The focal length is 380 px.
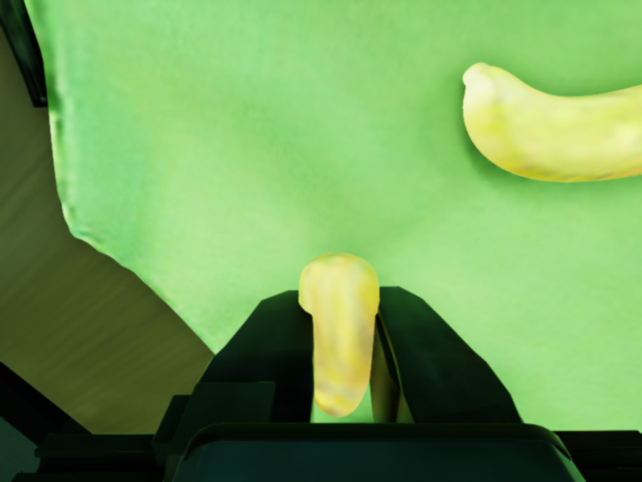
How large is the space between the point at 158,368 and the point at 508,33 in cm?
16.8

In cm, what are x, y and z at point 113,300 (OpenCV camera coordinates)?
(-8.0, 2.3, 14.5)

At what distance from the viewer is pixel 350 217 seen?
0.11 metres

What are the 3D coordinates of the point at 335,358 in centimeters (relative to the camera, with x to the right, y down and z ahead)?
(0.3, 2.6, 8.4)

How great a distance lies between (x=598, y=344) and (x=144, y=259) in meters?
0.15

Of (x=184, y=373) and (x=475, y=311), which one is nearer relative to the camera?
(x=475, y=311)

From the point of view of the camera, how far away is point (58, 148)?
0.11 metres

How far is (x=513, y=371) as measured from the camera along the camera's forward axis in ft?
0.43

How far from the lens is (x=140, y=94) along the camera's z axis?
0.346 ft

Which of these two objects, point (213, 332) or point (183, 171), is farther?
point (213, 332)

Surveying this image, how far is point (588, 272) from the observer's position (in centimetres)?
11.3

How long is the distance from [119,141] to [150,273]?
0.05 meters

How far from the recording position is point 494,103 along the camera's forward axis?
8.3 cm

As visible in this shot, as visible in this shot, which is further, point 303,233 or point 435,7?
point 303,233

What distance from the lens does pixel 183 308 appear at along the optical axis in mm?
139

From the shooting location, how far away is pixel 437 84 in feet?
0.32

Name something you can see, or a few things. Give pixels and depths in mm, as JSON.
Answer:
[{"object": "yellow banana", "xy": [519, 131], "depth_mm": 82}]

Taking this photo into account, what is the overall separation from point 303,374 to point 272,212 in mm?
64
